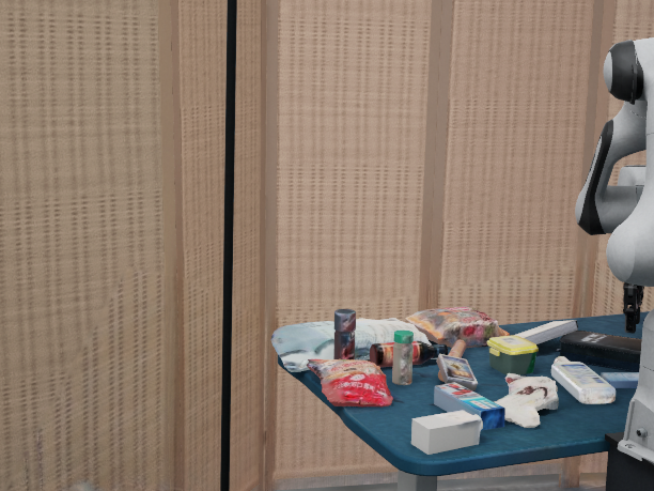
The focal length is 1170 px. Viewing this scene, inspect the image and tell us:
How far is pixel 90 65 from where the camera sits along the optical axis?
8.687 feet

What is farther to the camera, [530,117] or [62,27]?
[530,117]

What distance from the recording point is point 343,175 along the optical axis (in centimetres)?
334.6

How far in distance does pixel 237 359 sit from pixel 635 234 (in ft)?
5.283

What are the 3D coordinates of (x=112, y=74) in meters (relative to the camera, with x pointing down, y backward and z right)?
(-0.394, -2.691, -0.494)

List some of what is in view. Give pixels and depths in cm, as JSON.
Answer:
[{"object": "red food bag", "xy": [356, 374], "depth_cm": 219.1}, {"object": "white box", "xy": [533, 334], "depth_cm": 248.7}]

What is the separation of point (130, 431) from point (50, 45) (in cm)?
96.5

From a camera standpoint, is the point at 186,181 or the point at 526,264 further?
the point at 526,264

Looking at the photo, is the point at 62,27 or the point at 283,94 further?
the point at 283,94

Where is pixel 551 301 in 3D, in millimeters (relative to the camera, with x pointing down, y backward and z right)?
(169, -3547, 683)

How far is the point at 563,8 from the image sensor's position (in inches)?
132.86

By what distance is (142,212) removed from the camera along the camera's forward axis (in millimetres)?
2811

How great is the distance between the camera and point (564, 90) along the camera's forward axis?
342.4 cm

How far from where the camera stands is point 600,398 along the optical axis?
7.176 ft

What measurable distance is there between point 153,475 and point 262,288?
0.649m

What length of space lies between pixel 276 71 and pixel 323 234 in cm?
48.7

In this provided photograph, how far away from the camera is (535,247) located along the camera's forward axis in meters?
3.504

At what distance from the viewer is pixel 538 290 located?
11.589 ft
